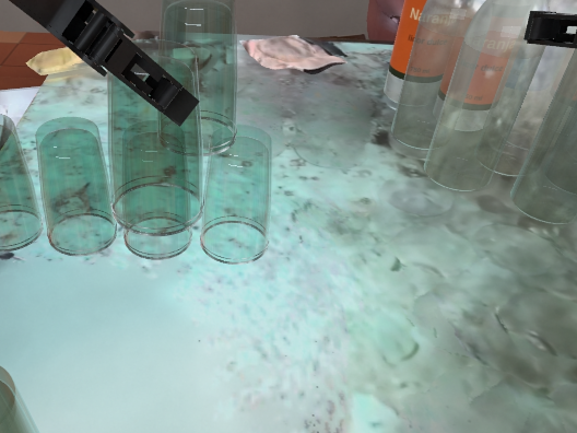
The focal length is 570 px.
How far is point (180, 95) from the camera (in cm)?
31.8
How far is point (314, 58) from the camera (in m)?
0.85
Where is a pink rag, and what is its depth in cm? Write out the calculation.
Pixel: (311, 62)
Endpoints: (243, 46), (345, 60)
Size in the image = sqrt((345 - 243)^2 + (60 - 46)^2) = 103 px
Actual size ≈ 15.6 cm
Distance from the camera = focal length * actual size / size in the image = 570 * 15.6 / 103 = 86.3 cm
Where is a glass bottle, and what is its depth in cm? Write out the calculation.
Pixel: (494, 94)
Endpoints: (452, 76), (522, 104)
Size in the image = sqrt((522 - 452)^2 + (104 - 76)^2) = 75 px
Actual size ≈ 7.0 cm
Distance from the camera = focal length * actual size / size in the image = 570 * 7.0 / 75 = 53.2 cm
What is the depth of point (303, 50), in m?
0.89
